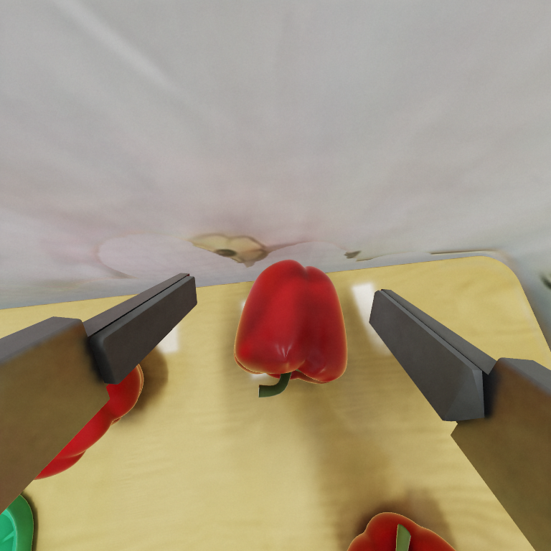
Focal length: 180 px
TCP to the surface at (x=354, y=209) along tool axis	3 centimetres.
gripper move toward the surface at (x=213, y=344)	Left 6 centimetres / down 8 centimetres / forward 6 centimetres.
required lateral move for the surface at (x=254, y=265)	Left.
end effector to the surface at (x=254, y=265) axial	9 centimetres.
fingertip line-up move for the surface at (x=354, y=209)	Right 4 centimetres / up 4 centimetres.
